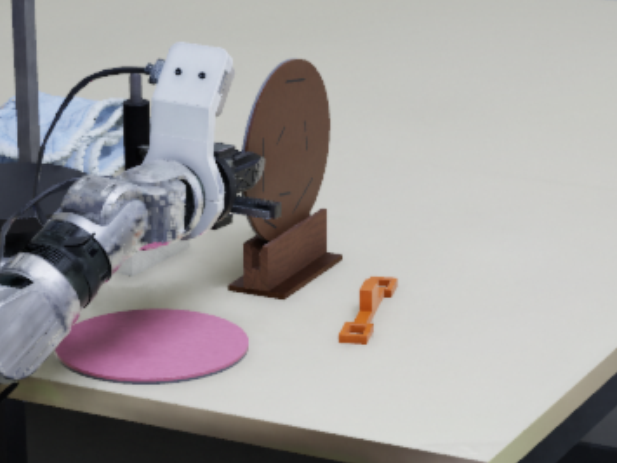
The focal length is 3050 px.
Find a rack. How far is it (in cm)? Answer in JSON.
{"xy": [292, 249], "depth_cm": 241.9}
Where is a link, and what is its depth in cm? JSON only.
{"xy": [374, 289], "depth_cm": 234.5}
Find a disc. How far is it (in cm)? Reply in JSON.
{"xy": [164, 340], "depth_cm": 229.5}
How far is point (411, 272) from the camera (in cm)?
244.3
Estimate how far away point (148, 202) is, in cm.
216.9
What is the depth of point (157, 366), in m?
2.245
